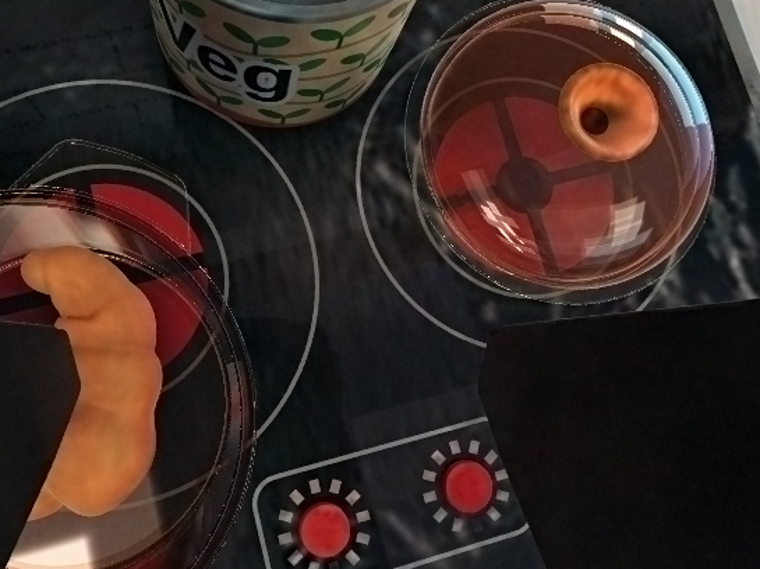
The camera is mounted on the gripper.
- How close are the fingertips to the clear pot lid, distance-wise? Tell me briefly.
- Estimated at 10.4cm.
